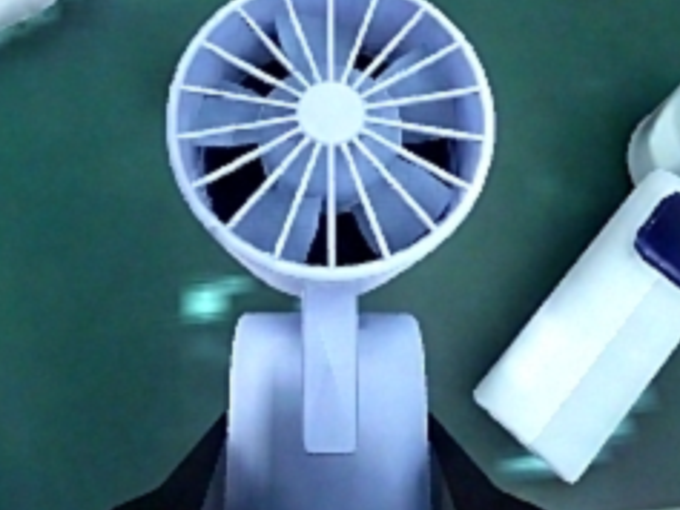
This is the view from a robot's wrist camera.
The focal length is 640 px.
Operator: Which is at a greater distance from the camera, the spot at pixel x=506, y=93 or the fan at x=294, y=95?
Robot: spot at pixel x=506, y=93
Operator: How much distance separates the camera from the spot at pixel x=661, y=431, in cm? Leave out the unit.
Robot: 22.3
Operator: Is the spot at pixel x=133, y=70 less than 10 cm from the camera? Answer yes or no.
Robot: No
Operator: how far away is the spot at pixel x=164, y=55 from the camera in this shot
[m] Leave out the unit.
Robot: 0.252
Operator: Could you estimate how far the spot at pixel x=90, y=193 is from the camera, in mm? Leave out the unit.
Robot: 237
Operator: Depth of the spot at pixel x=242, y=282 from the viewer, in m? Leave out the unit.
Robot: 0.231
